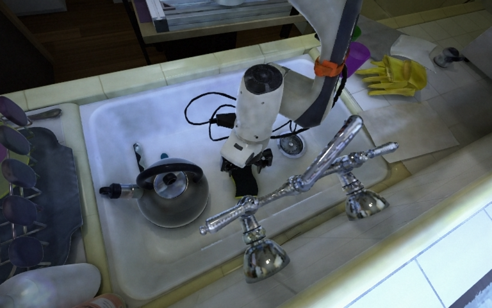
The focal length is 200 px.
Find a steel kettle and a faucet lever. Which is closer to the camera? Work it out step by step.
Steel kettle: at (171, 208), depth ≈ 46.9 cm
Faucet lever: at (249, 203), depth ≈ 25.7 cm
Comparison: 25.7 < 46.9
Answer: faucet lever
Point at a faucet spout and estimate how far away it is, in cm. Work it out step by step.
Position in the image: (316, 169)
Edge pixels: (297, 190), (360, 116)
Size in pixels = √((360 − 297)² + (190 − 116)²) = 97 px
Real size ≈ 16.4 cm
Distance from the camera = focal length × real size / size in pixels = 200 × 16.4 / 97 = 33.8 cm
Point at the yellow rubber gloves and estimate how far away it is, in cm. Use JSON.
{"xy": [403, 81], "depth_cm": 60.5}
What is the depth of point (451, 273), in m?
0.178
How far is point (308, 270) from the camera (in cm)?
21.8
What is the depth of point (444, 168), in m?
0.418
